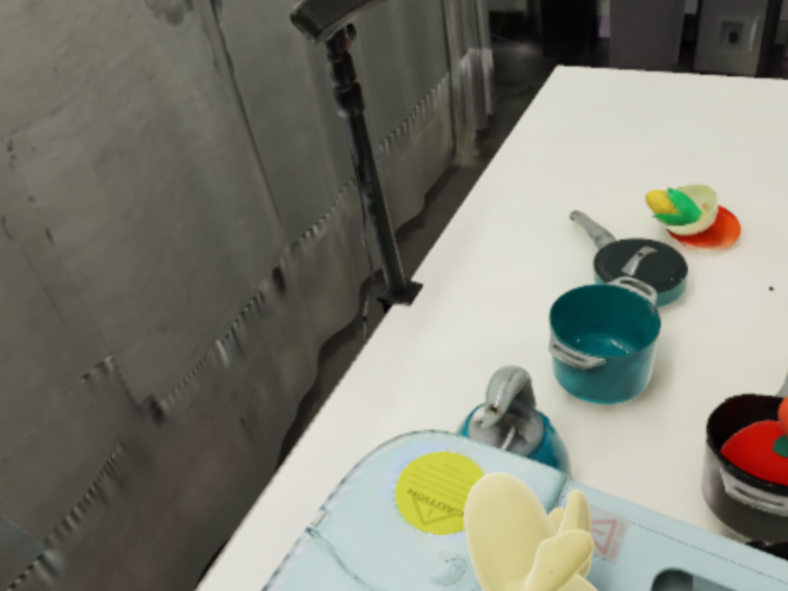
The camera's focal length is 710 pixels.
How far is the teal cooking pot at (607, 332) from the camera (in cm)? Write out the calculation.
Actual size ≈ 13.5 cm
Edges: (604, 283), (604, 404)
Size in the image = 404 - 283 = 121 px
Distance = focal length * actual size / size in the image = 710 * 13.5 / 121 = 79.2 cm
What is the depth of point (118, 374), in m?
1.150
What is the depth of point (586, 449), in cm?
72.7
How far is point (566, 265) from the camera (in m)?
0.957
